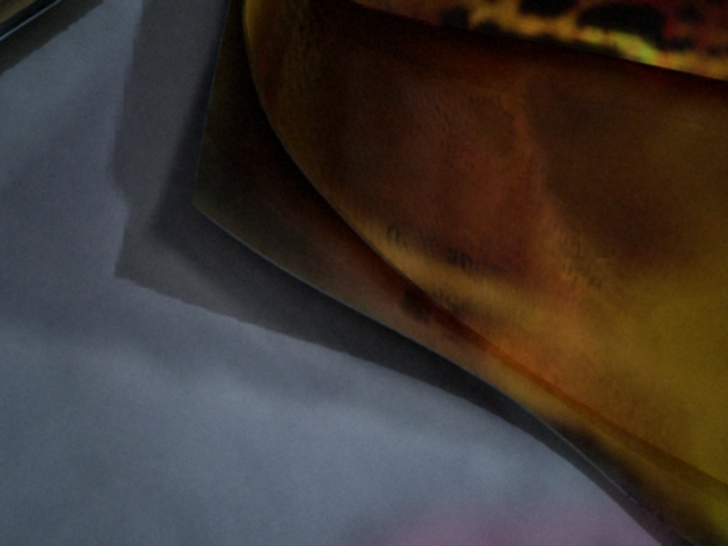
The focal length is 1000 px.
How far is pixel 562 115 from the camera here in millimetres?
137

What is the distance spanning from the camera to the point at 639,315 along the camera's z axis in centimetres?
13.6

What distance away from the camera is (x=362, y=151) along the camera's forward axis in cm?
12.5

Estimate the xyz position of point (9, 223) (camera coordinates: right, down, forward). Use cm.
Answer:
(-5.1, -0.7, 14.5)

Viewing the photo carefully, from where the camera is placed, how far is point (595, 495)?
13.8 cm

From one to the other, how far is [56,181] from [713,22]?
3.67 inches

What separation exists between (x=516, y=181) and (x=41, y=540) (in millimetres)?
84

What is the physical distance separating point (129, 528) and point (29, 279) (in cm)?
3.8

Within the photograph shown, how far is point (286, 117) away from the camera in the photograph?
0.387 ft

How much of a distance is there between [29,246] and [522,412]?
74 millimetres

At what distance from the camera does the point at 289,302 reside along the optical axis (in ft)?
0.47

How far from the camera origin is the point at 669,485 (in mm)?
134

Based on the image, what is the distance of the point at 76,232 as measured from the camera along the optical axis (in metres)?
0.14

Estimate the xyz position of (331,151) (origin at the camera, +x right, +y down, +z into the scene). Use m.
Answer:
(-0.004, -0.015, 0.122)

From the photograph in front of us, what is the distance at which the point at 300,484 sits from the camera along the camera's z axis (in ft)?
0.46

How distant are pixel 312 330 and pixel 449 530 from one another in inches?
1.33

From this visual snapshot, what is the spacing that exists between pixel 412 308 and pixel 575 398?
0.082 ft

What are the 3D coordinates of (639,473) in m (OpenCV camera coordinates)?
(0.037, 0.027, 0.135)
